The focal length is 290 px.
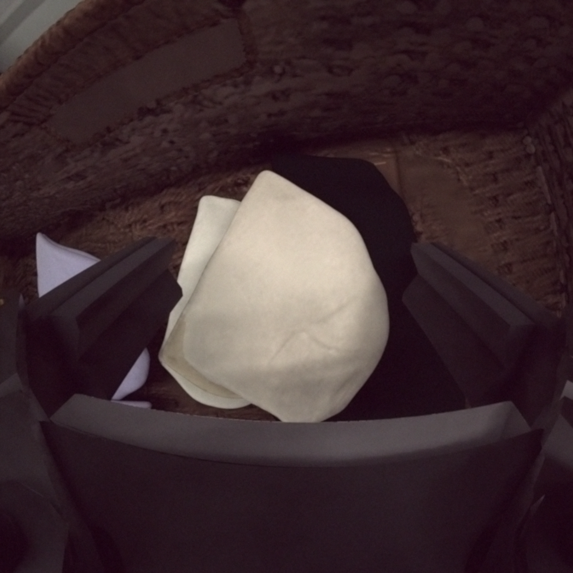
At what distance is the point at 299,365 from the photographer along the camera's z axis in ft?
0.348

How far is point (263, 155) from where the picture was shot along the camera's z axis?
135 millimetres

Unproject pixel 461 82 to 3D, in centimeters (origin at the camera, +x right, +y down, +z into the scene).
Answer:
(7.2, -8.4, 8.2)

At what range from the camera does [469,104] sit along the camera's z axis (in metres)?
0.098

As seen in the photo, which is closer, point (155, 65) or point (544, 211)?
point (155, 65)

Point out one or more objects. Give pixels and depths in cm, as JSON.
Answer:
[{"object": "cream sock", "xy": [265, 332], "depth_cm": 10.8}]

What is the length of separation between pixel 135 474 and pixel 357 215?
108mm

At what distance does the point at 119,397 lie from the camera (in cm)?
13.6

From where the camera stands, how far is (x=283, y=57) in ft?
0.244

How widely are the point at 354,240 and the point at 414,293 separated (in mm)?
29

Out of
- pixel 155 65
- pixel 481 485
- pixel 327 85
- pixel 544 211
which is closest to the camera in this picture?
pixel 481 485

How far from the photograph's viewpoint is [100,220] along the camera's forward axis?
153 millimetres

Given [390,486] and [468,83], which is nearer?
[390,486]

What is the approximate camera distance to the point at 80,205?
0.484ft

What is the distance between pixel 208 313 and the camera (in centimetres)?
10.6

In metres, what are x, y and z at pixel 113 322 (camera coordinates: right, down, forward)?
(-0.042, 0.009, 0.062)

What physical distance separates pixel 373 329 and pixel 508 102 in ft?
0.438
